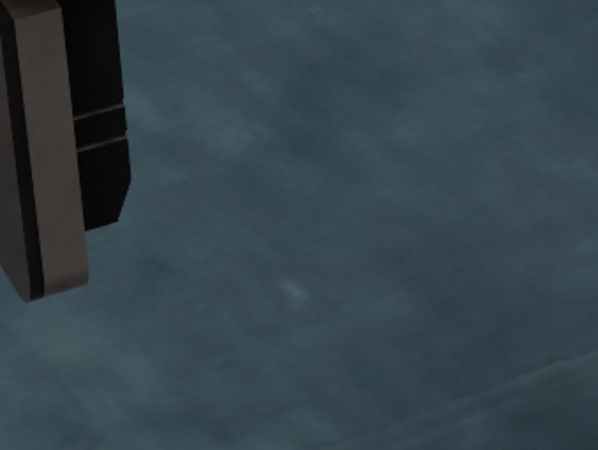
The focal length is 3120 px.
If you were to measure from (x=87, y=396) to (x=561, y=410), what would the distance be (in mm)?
88

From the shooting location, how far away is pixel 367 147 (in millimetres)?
638

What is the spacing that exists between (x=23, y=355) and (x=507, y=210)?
102 mm

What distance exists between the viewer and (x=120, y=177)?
331 mm

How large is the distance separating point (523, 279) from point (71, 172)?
0.937 feet

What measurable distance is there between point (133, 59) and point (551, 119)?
0.302 ft

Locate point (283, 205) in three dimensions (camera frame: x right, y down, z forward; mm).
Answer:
(-3, -4, 623)

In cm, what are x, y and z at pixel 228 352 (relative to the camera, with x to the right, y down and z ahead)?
(-1.3, 2.4, 58.6)

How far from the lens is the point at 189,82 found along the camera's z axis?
2.167 feet

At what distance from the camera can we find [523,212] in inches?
24.33

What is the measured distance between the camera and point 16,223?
327 millimetres

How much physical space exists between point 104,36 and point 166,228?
29.9 cm

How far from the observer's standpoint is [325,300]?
0.60 metres

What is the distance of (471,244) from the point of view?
61.0cm

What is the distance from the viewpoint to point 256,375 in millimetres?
580

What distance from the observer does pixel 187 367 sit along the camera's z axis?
58.3 centimetres

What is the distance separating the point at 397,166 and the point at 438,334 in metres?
0.06

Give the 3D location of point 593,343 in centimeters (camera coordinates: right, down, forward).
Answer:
(5.5, 2.2, 58.4)
